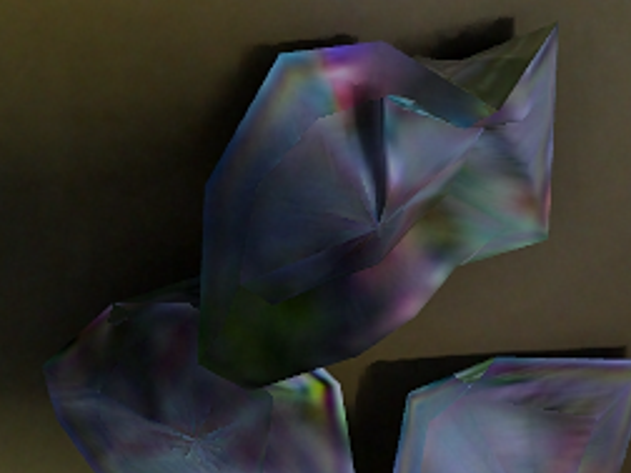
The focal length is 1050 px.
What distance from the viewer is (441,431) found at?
0.551 feet

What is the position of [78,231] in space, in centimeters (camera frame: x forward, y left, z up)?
(16.1, 3.6, 0.1)

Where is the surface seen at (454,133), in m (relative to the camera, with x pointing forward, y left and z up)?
(0.129, -0.017, 0.012)

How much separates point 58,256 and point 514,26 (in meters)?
0.077

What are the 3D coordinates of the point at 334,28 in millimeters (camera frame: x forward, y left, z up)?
(139, -3, 27)

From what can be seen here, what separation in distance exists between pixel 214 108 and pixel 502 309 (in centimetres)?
5.6

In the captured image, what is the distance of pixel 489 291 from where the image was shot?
0.541 ft

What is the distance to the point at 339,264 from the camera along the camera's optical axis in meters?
0.139

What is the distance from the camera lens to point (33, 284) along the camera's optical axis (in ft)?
0.551

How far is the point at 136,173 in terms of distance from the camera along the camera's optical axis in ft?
0.505

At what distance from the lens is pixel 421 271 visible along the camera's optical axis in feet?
0.480

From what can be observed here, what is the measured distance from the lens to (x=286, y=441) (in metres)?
0.175

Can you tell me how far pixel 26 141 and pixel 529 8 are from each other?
0.072m

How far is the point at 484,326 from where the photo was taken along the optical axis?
170mm

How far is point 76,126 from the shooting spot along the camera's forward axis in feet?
0.490
